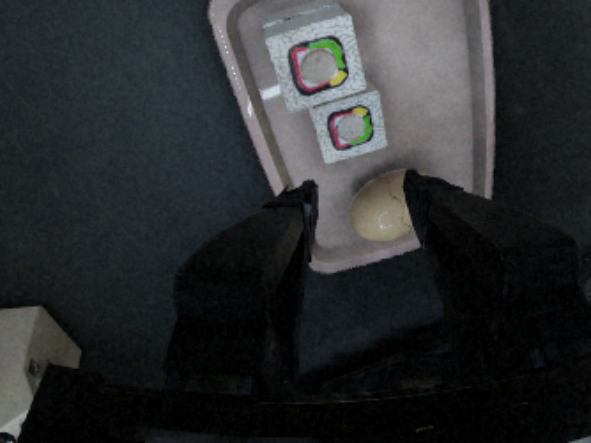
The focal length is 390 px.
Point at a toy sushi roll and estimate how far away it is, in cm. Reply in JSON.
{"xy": [321, 66], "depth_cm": 16.5}
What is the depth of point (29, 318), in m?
0.242
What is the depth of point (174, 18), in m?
0.178
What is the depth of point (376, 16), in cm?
20.0
